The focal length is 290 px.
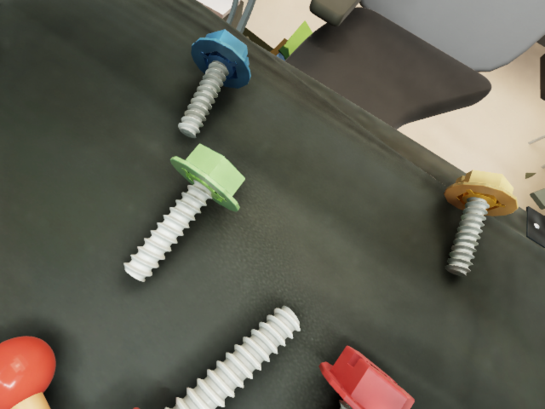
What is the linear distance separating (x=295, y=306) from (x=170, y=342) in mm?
54

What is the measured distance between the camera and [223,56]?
15.9 centimetres

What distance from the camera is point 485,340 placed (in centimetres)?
14.7

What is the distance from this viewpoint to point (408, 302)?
0.15 metres

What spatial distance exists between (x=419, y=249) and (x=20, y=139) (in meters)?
0.21

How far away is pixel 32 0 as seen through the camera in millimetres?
177

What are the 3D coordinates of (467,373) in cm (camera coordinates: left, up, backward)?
(-9.2, -8.0, -13.7)

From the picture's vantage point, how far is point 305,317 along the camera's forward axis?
5.10 inches

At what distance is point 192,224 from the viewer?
5.37 inches

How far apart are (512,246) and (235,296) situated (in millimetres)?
179

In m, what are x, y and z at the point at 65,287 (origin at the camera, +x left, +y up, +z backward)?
(0.080, -0.032, -0.112)

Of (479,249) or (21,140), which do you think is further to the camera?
(479,249)

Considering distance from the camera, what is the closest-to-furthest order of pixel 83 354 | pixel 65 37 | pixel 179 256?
1. pixel 83 354
2. pixel 179 256
3. pixel 65 37

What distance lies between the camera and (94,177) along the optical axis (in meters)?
0.14

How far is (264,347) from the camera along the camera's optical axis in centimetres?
10.3

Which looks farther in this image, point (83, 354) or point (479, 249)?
point (479, 249)

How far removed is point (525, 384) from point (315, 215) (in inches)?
5.19
